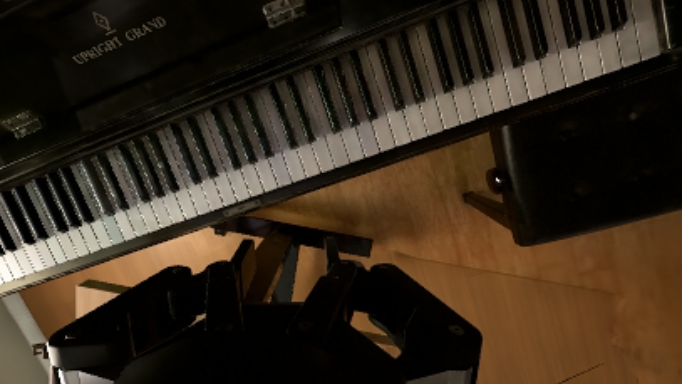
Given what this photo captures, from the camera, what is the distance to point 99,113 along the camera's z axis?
0.366m

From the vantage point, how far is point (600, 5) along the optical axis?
1.465 ft

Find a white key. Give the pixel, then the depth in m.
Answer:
(270, 180), 0.492 m

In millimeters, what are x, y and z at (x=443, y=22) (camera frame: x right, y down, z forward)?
(136, -229, 461)

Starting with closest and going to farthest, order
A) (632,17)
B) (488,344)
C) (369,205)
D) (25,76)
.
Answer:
(25,76) < (632,17) < (369,205) < (488,344)

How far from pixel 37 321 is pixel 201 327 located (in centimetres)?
196.7

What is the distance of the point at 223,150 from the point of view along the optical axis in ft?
1.596

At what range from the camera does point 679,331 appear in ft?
4.467

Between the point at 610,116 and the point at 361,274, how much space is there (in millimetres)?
825

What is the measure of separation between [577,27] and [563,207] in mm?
452

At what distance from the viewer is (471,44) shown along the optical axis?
0.464 metres

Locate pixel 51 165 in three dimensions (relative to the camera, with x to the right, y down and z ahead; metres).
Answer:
(-0.446, -0.040, 0.455)

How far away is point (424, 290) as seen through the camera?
128 millimetres

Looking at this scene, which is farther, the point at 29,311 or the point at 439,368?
the point at 29,311

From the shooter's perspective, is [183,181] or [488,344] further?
[488,344]

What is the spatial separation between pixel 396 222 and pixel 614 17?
0.907 m

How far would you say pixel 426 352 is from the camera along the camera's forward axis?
0.325 ft

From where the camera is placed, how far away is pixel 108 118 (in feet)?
1.198
